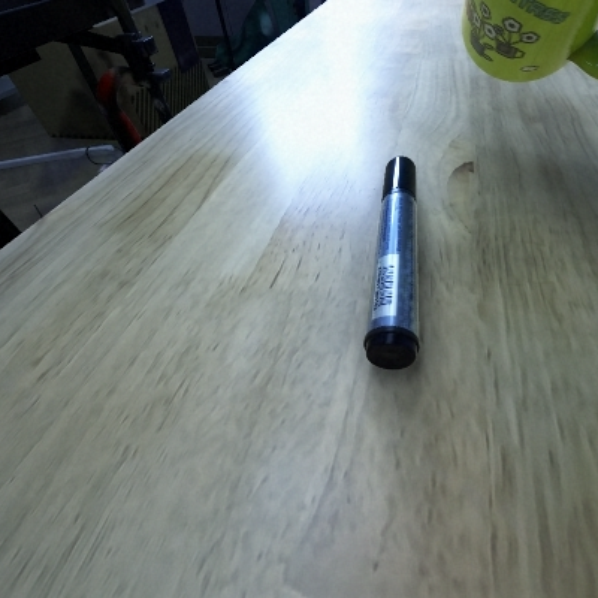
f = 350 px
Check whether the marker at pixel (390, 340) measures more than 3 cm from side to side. nope
